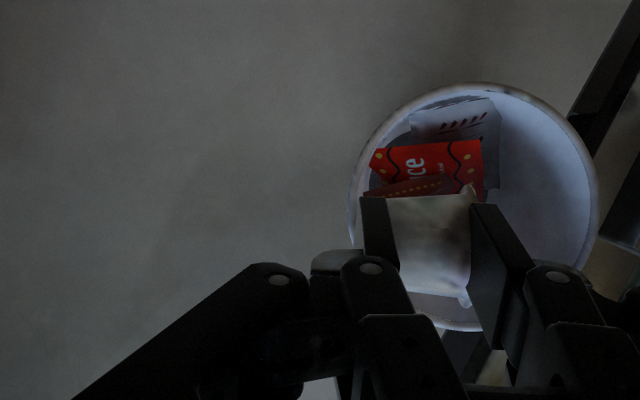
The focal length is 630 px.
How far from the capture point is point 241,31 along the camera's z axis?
32.7 centimetres

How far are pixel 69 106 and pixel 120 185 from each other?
4.9cm

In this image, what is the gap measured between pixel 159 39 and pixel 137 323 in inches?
6.02

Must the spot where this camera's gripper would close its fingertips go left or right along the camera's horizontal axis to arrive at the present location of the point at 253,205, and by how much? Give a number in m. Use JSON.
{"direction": "left", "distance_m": 0.063}

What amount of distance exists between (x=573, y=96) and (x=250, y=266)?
0.260 metres

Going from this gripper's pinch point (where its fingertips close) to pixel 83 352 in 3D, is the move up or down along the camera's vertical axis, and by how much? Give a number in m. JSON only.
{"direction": "down", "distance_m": 0.075}

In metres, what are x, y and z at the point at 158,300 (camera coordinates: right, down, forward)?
(-0.088, 0.055, 0.341)

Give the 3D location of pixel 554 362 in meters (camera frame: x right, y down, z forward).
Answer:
(0.039, 0.027, 0.104)

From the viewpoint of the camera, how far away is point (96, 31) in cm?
32.8

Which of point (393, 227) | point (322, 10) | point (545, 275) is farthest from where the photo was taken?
point (322, 10)

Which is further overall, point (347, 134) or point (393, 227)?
point (347, 134)

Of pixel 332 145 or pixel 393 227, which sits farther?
pixel 332 145

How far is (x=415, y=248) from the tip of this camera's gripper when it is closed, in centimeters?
0.8

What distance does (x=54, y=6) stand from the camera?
0.327 metres

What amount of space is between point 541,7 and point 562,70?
34mm

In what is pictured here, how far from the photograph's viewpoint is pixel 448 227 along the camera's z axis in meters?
0.167

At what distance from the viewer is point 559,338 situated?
10.3cm

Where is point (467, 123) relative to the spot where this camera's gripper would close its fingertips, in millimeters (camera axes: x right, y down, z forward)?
(30, -39, 75)

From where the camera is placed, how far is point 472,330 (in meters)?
0.225

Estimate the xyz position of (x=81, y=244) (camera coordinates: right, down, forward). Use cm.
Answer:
(-12.9, 2.4, 33.9)

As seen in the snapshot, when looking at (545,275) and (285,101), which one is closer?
(545,275)

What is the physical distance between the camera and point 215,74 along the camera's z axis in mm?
329

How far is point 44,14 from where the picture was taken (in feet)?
1.074

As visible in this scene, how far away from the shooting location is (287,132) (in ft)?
1.088

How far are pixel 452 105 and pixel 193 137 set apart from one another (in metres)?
0.154

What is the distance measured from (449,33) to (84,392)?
28.1 cm

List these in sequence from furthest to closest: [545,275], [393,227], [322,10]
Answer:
[322,10] → [393,227] → [545,275]
